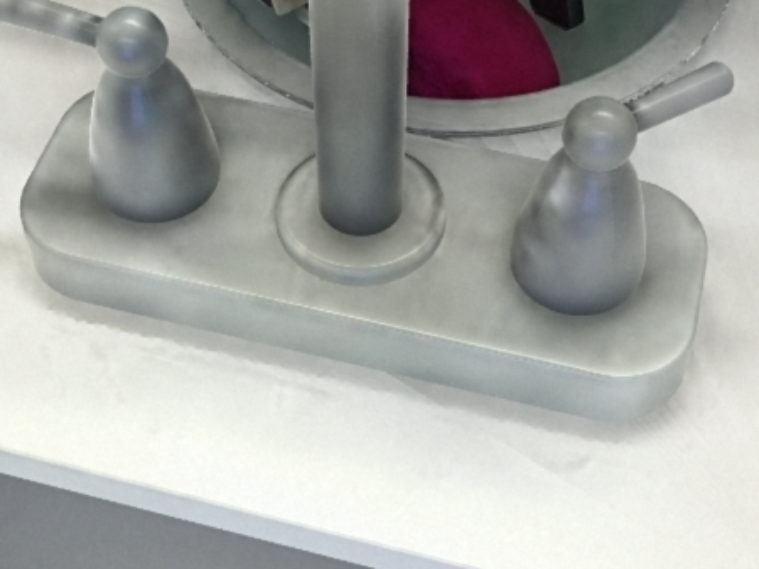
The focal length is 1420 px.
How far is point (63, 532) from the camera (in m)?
0.35
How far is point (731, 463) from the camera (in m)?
0.31
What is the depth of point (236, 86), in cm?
37.3
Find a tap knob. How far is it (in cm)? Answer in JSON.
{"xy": [161, 137], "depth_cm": 30.8}
